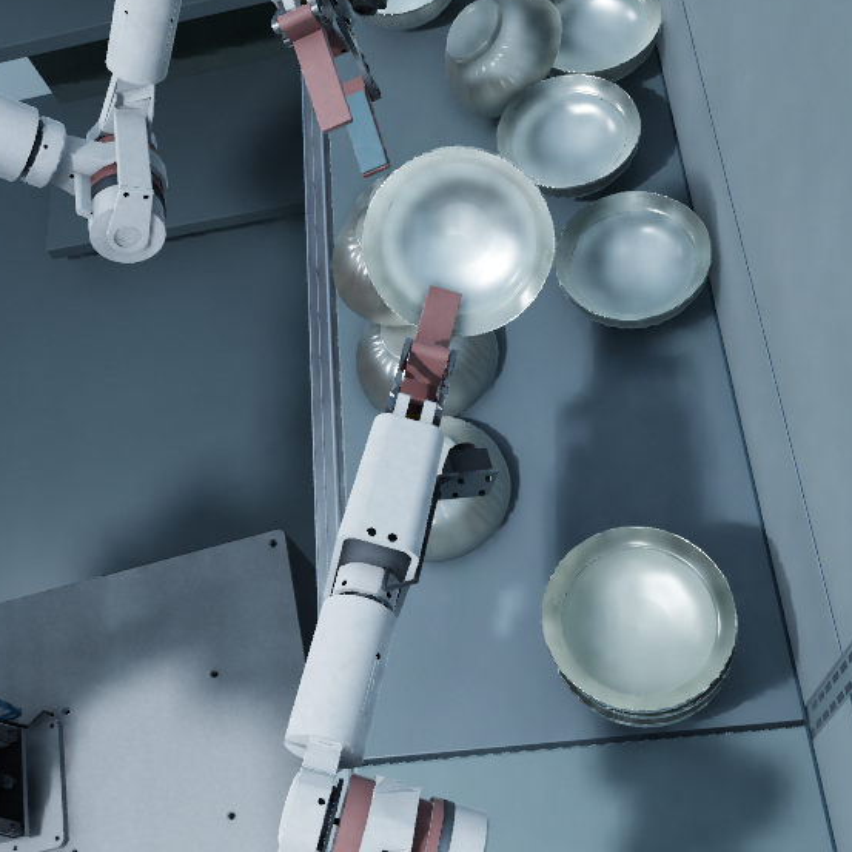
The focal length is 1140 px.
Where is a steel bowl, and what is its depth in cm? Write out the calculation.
Location: (667, 607)
Edge pixels: (542, 620), (736, 620)
Apparent span = 736 - 542 = 194 px
Actual span ≈ 11.6 cm
Depth = focal length · actual span / apparent span = 1140 · 11.6 / 194 = 68.2 cm
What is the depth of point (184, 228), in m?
2.319
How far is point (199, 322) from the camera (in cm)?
231.3
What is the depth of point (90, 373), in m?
2.324
